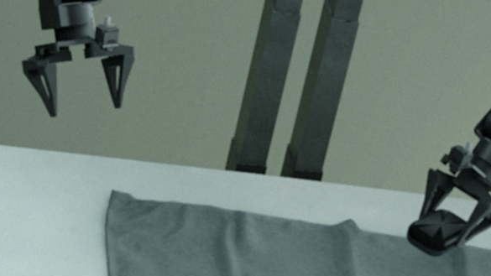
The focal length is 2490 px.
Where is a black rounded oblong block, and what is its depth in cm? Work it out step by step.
Location: (441, 237)
Edges: (414, 220), (456, 241)
Apparent size = sqrt((456 - 414)^2 + (241 - 220)^2) = 47 px
Actual size: about 6.6 cm
Distance from the camera = focal length * actual size / apparent size = 2490 * 6.6 / 47 = 349.7 cm
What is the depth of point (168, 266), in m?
3.466
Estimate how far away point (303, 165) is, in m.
4.044
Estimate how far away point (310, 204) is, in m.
3.695
